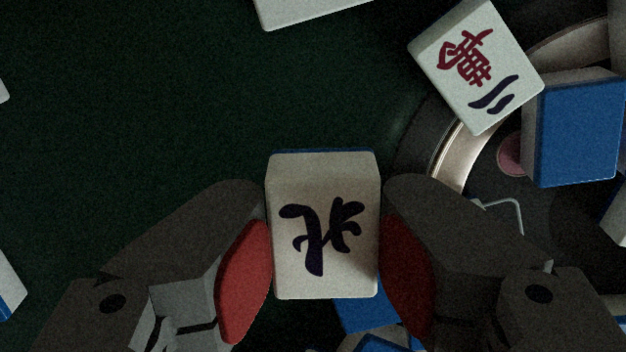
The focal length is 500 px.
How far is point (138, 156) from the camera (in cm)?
23.8
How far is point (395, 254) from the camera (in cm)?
14.4
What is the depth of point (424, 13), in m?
0.209
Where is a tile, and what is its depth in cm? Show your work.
Position in the image: (321, 240)
Endpoints: (321, 147), (325, 297)
Span in pixels = √((325 - 321)² + (297 - 147)²) = 150 px
Real span ≈ 4.9 cm
Distance = focal length · real span / span in pixels = 500 · 4.9 / 150 = 16.3 cm
